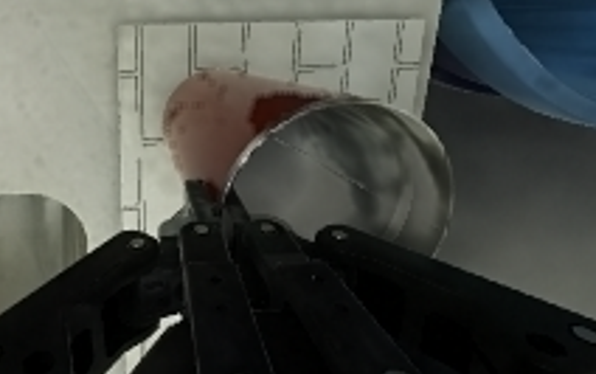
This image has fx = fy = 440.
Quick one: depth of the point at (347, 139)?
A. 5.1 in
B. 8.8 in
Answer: B. 8.8 in
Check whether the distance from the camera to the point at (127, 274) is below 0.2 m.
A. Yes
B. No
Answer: A. Yes
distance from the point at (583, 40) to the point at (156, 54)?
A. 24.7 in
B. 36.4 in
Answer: A. 24.7 in
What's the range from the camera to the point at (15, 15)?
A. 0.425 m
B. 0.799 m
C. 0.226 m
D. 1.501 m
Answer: C. 0.226 m
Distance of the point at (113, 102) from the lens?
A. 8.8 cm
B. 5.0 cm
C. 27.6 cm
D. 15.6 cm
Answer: C. 27.6 cm
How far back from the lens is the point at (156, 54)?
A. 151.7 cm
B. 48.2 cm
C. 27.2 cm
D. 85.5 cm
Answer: C. 27.2 cm
